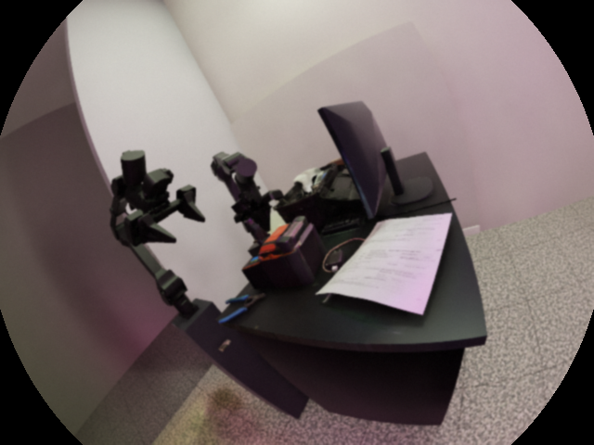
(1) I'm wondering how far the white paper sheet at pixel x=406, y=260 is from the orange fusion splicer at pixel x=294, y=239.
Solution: Approximately 24.9cm.
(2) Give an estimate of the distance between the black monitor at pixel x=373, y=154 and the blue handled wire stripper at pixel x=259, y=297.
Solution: Approximately 49.5cm.
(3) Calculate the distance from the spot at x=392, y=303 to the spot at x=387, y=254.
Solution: Approximately 12.8cm.
